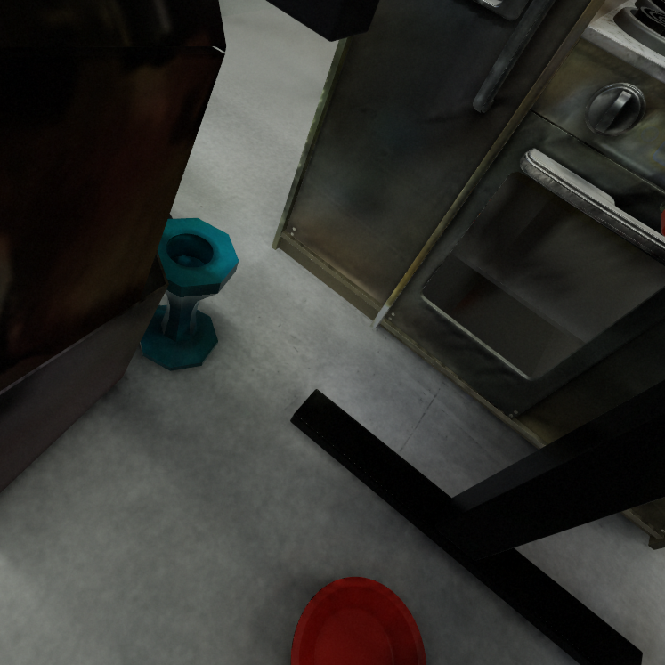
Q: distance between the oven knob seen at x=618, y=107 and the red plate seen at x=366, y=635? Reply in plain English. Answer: Measured in 3D, the distance from the oven knob seen at x=618, y=107 to the red plate seen at x=366, y=635 is 684 millimeters.
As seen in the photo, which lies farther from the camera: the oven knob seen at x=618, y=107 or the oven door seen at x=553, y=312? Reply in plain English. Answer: In terms of distance to the camera, between the oven knob seen at x=618, y=107 and the oven door seen at x=553, y=312 the larger belongs to the oven door.
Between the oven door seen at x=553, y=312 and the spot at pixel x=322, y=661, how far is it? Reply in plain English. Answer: Taking depth into account, the spot at pixel x=322, y=661 and the oven door seen at x=553, y=312 are 579 millimeters apart.
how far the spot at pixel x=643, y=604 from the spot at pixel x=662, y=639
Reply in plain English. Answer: The estimated distance from the spot at pixel x=662, y=639 to the spot at pixel x=643, y=604 is 47 millimeters.
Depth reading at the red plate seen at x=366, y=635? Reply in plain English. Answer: The red plate seen at x=366, y=635 is at a depth of 597 millimeters.
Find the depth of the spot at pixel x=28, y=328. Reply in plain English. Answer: From the viewpoint of this photo, the spot at pixel x=28, y=328 is 404 millimeters away.
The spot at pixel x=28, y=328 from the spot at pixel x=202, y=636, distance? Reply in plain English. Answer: Going straight from the spot at pixel x=28, y=328 to the spot at pixel x=202, y=636 covers 419 millimeters.
